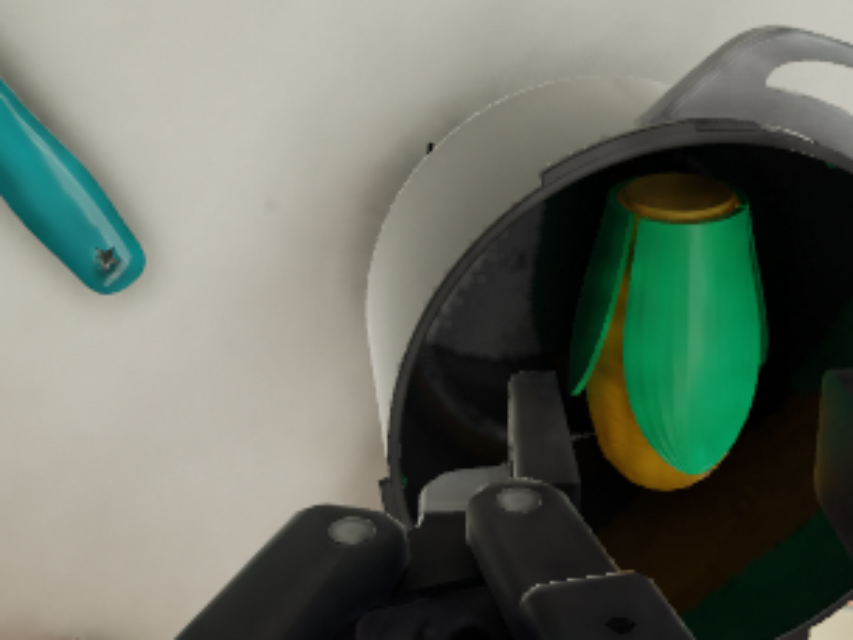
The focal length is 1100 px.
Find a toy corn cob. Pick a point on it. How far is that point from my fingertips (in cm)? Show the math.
Where the fingertips would meet: pixel (683, 423), depth ≈ 16.9 cm
Toy corn cob: pixel (688, 293), depth ≈ 23.6 cm
Forward = object depth - fingertip depth = 23.6 - 16.9 = 6.7 cm
Right of the fingertips ≈ 1.6 cm
Down from the fingertips ≈ -2.0 cm
Total distance = √(forward² + right² + down²) = √(6.7² + 1.6² + (-2.0)²) = 7.2 cm
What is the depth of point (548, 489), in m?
0.124
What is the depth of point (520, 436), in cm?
14.3
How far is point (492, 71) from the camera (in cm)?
26.7
